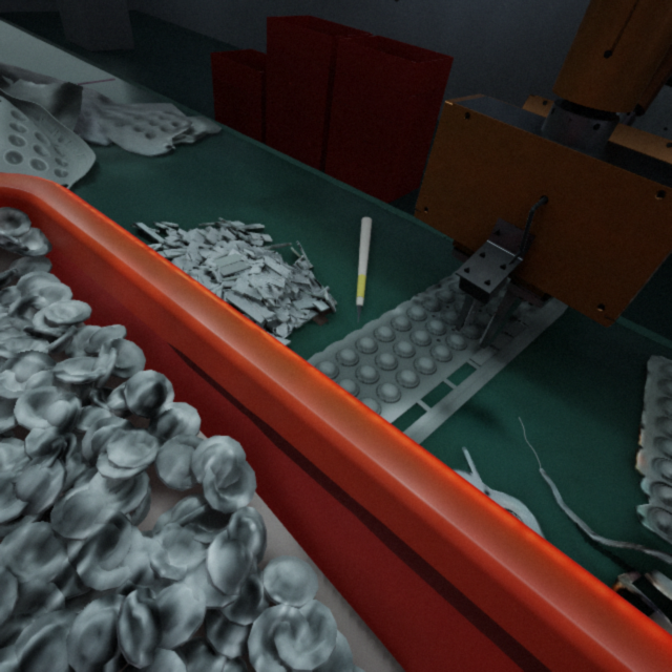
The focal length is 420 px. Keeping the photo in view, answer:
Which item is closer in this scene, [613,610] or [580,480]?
[613,610]

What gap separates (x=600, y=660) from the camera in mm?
108

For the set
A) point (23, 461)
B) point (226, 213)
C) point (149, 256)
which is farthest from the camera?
point (226, 213)

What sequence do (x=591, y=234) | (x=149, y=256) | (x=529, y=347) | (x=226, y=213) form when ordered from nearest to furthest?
1. (x=149, y=256)
2. (x=591, y=234)
3. (x=529, y=347)
4. (x=226, y=213)

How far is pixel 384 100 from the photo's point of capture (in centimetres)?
192.3

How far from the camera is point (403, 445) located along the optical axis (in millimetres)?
145

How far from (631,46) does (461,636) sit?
261mm

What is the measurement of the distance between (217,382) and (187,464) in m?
0.036

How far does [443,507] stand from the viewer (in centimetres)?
13.0

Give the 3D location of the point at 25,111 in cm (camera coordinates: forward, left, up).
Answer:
(57.9, 42.4, 30.7)

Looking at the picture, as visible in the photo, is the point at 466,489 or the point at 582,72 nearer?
the point at 466,489

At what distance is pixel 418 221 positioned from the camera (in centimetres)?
54.8

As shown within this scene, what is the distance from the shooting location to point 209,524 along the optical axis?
6.17 inches

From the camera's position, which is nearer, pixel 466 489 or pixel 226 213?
pixel 466 489

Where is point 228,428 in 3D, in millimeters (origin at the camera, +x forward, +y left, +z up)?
(185, 47, -41)

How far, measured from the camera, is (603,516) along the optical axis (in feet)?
0.920

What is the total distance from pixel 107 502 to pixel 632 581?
28.3 cm

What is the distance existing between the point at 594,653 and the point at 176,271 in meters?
0.201

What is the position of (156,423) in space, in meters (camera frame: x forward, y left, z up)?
(0.170, 0.072, -0.035)

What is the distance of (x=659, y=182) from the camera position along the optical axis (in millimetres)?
213

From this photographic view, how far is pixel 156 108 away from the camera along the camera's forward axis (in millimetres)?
662

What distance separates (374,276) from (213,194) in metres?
0.238

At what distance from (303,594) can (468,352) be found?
0.901ft
